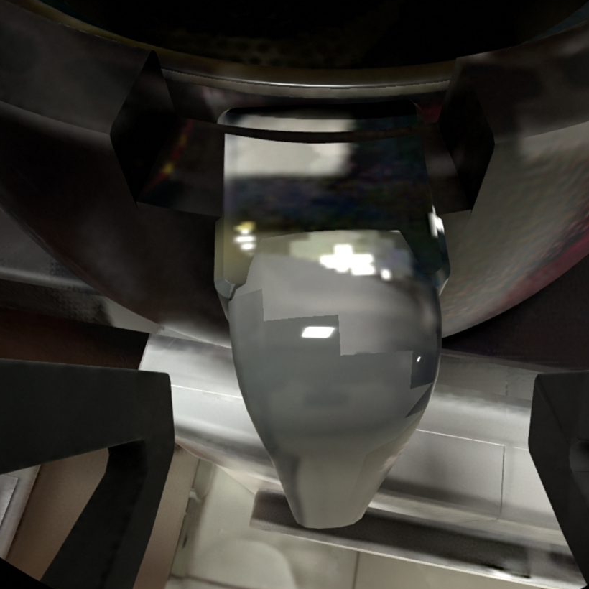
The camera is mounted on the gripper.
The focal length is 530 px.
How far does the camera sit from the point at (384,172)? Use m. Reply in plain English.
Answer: 0.11m, roughly.
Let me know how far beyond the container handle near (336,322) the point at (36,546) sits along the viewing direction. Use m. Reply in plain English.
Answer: by 0.33m
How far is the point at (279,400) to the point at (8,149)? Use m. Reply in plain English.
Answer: Close to 0.07m.
